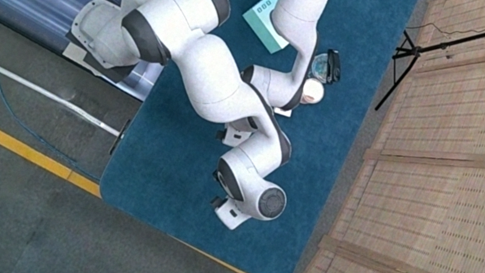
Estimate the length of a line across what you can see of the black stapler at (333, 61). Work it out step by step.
Physical span ≈ 11.7 cm
Opposite edges: (332, 82), (334, 49)
Apparent span = √((334 − 332)² + (82 − 49)²) = 33 px
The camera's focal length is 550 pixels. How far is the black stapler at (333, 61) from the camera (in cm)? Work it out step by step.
Distance = focal length × physical span ÷ apparent span = 550 × 11.7 ÷ 33 = 195.0 cm
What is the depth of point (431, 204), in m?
2.192
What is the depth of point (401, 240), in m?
2.219
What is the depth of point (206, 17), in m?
1.061
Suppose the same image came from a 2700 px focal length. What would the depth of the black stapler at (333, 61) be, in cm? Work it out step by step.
Distance = focal length × physical span ÷ apparent span = 2700 × 11.7 ÷ 33 = 957.3 cm
